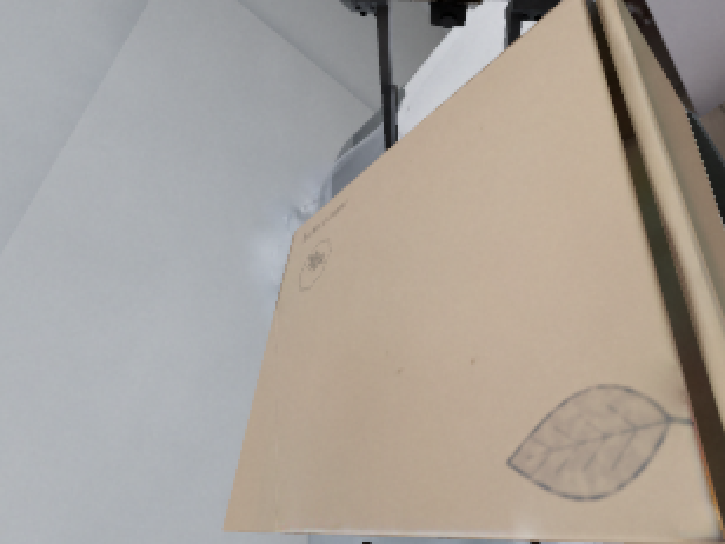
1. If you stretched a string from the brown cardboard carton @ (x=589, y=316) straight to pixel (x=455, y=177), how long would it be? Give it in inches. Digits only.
4.0
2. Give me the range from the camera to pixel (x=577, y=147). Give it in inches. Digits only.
5.3
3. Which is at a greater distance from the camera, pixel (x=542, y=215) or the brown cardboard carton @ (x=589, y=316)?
pixel (x=542, y=215)
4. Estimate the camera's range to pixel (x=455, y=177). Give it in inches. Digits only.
7.5
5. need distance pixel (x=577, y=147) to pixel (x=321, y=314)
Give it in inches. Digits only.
6.3
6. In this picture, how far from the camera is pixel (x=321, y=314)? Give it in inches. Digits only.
9.7
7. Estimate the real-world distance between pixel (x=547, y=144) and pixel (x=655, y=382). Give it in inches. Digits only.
3.8
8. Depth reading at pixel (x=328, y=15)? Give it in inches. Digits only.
57.2
